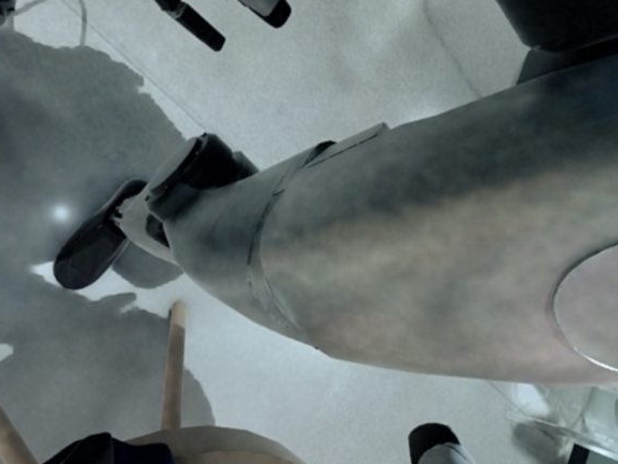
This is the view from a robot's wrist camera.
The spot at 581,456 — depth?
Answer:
138.6 centimeters
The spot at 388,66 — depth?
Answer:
97.6 centimeters
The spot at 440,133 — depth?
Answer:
12.5 centimeters
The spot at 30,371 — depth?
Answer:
58.9 centimeters
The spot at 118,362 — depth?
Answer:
65.6 centimeters
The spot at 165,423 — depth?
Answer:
46.8 centimeters
